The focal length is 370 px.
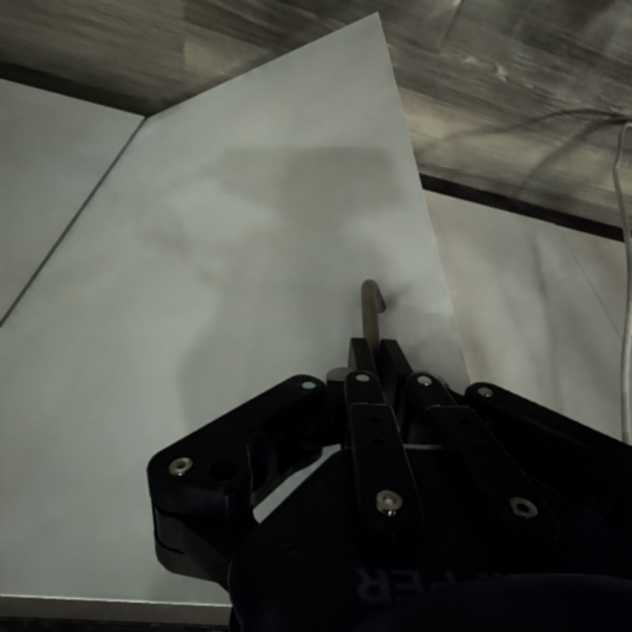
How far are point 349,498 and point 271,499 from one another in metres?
0.110

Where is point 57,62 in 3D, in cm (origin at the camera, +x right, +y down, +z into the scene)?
(-50.0, -49.1, 72.1)

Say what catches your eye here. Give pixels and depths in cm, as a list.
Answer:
- power cord [627, 328]: 47.9 cm

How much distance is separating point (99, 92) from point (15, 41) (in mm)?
147

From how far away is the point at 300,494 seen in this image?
0.079 metres

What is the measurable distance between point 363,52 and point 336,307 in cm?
42.0

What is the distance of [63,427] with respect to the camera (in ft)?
0.854

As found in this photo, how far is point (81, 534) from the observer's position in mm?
202

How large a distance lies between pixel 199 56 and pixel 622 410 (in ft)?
2.895

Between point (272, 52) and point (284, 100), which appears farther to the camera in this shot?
point (272, 52)

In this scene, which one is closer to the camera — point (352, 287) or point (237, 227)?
point (352, 287)

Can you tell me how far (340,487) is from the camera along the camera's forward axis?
3.21 inches

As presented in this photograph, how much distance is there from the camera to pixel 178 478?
7.9cm

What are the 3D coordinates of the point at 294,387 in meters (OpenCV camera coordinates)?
(-0.007, 0.023, 0.117)

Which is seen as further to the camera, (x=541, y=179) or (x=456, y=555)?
(x=541, y=179)

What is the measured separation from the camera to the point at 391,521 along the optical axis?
0.066 meters

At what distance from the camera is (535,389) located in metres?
0.530

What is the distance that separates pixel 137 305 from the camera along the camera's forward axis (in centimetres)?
31.9
